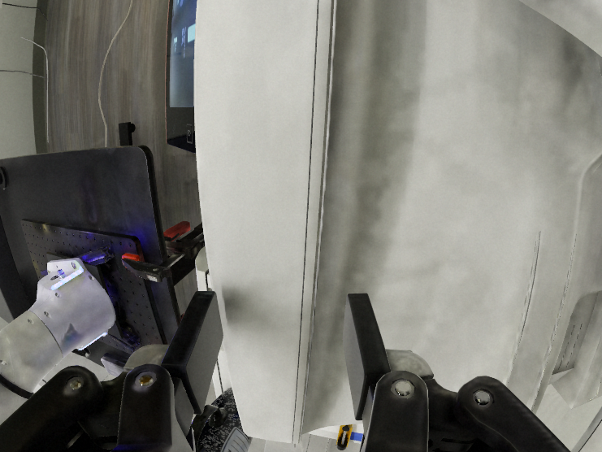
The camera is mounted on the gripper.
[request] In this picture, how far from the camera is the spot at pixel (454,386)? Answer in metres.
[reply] 0.153 m
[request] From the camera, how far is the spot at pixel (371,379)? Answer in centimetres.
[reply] 7.0 cm
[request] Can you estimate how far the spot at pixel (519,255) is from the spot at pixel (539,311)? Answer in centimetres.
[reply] 3.6 cm
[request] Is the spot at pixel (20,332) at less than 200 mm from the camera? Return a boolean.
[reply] False
